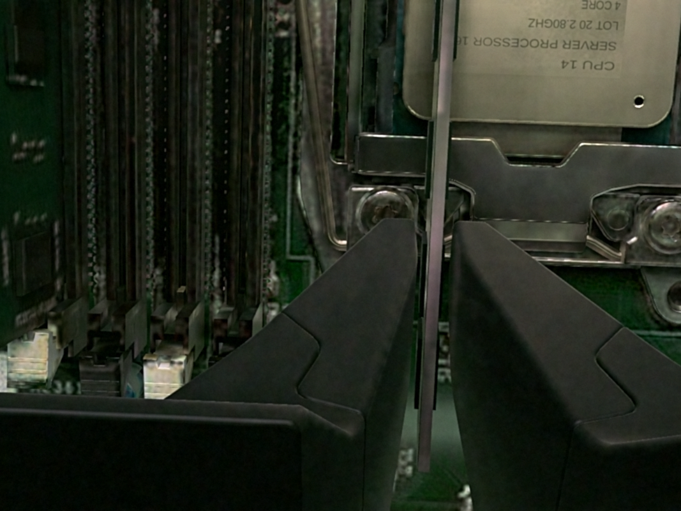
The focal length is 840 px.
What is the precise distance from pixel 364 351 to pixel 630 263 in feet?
0.28

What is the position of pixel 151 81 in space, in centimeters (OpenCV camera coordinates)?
(-3.2, -2.9, 14.3)

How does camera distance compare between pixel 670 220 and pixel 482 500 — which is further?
pixel 670 220

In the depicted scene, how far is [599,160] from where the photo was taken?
0.441 feet

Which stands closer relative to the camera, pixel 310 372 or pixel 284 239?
pixel 310 372

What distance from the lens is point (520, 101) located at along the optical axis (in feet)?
0.43

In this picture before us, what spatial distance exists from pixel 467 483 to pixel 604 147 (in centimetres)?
6.5

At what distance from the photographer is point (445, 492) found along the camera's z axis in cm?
15.4

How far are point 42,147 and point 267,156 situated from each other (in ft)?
0.12

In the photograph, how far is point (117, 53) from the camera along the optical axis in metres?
0.14

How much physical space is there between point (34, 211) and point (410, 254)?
6.8 centimetres

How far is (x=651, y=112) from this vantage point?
0.13 m

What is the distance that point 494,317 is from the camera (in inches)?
3.15

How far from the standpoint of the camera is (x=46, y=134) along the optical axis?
0.441ft

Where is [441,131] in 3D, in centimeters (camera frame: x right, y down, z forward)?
(1.2, -1.5, 10.2)

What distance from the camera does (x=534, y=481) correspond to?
69 millimetres

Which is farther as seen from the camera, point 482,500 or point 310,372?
point 482,500
